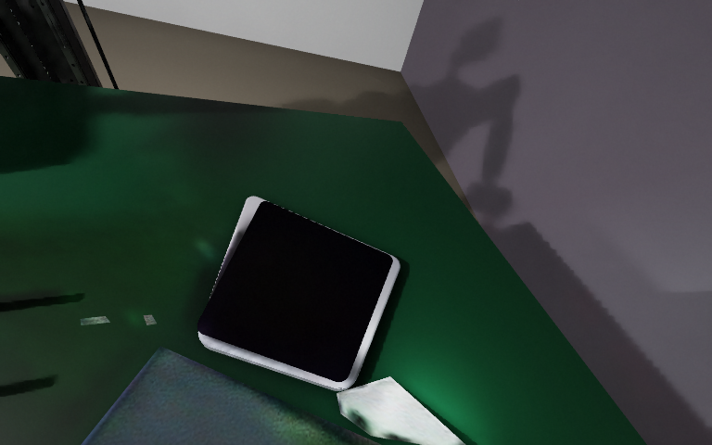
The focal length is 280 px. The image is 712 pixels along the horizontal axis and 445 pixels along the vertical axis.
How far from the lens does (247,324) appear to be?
199 millimetres

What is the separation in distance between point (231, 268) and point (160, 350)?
0.069 meters

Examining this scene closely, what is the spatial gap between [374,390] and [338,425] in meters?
0.031

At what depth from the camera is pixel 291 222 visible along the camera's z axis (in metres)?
0.264

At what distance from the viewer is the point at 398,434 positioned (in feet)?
0.587

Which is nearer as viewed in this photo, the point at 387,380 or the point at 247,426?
the point at 247,426

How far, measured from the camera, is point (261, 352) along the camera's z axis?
0.620 ft

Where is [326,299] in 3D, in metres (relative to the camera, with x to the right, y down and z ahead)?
(-0.023, 0.062, 0.223)

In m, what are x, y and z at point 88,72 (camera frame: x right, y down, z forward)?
(-0.677, -0.379, 0.703)

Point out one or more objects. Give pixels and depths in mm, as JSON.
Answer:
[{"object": "white framed tablet", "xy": [308, 276], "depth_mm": 232}]

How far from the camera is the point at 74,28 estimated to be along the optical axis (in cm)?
70.0

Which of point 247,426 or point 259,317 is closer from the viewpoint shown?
point 247,426

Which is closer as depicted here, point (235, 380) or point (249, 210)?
point (235, 380)

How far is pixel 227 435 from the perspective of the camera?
6.50 inches

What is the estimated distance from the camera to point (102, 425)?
0.156 m

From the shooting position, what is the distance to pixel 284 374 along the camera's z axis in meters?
0.189

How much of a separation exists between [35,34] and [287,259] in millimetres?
908
